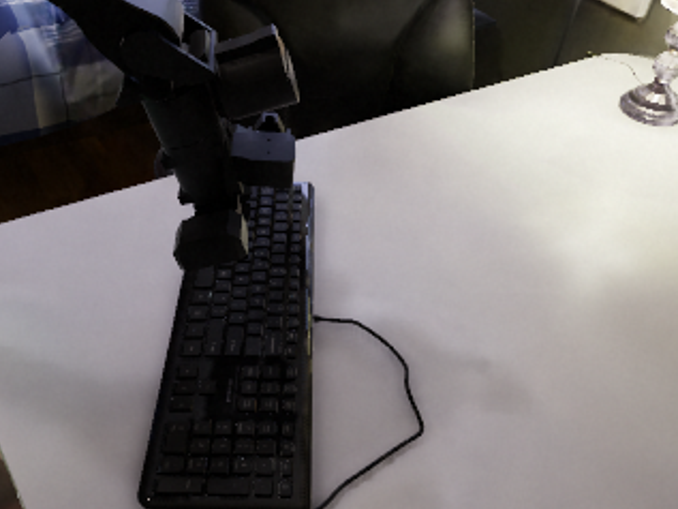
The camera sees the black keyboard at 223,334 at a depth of 0.750m.
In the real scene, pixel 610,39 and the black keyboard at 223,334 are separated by 1.089m, point to point.
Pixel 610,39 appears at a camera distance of 1.504m.
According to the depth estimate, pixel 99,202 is 0.912m from the camera.
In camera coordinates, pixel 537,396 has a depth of 0.765m.
